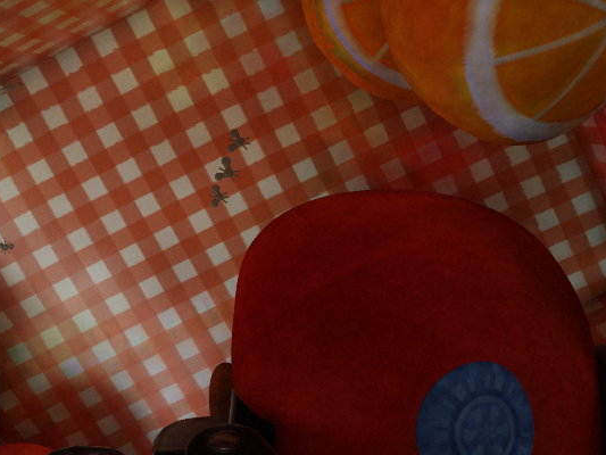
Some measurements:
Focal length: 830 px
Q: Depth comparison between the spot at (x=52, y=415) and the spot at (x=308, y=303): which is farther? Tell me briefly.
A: the spot at (x=52, y=415)
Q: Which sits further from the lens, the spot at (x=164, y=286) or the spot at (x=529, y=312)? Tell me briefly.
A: The spot at (x=164, y=286), by depth.
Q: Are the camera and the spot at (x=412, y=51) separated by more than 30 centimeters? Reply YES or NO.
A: NO
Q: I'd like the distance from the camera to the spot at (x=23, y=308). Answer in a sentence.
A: It's about 23.0 centimeters away.
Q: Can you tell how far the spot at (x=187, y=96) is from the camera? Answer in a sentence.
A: The depth is 21.7 centimeters.
